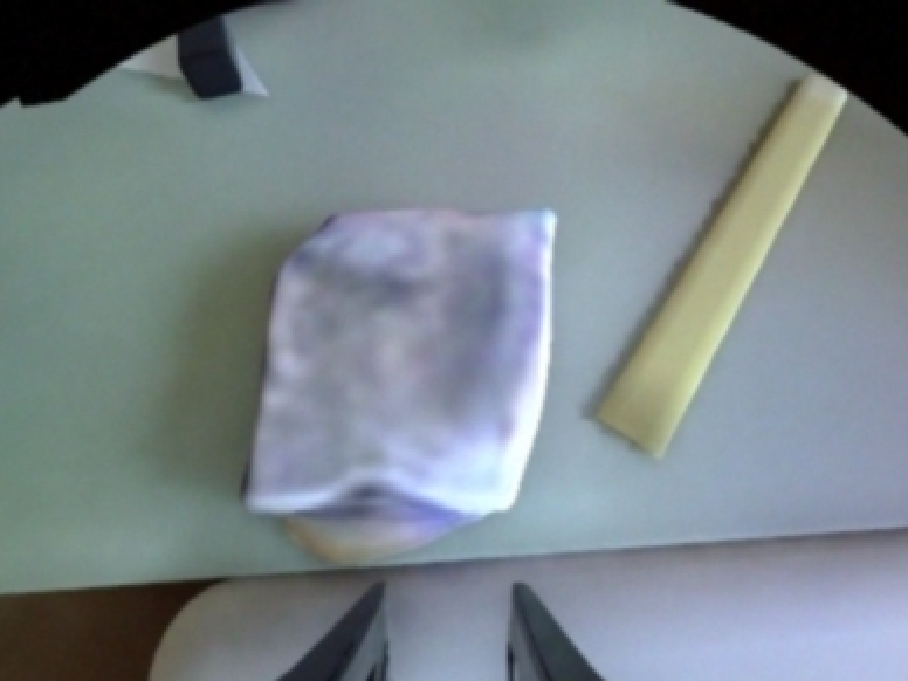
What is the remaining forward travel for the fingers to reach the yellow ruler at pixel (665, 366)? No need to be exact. 0.06 m
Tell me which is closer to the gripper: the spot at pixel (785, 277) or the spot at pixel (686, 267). the spot at pixel (686, 267)
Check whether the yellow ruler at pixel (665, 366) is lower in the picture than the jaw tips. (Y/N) N
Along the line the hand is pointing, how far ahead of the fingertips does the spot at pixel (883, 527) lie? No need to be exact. 0.03 m
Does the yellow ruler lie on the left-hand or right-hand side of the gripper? right
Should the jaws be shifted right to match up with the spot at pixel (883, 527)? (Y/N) Y
